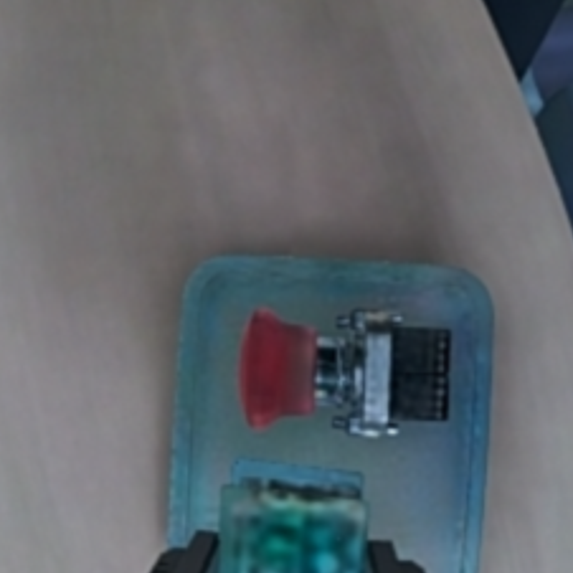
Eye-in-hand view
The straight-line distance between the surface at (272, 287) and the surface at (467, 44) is 149 millimeters.
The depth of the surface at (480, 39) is 281 millimeters.
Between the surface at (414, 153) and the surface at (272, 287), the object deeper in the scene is the surface at (414, 153).
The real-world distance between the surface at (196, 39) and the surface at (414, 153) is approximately 114 millimeters.
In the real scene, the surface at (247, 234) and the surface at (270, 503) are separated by 150 millimeters, point to point.
